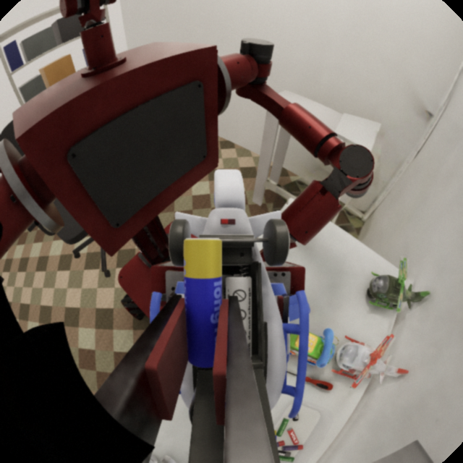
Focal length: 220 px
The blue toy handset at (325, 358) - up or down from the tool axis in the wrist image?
down
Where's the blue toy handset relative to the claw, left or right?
right
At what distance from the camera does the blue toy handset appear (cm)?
35.4cm
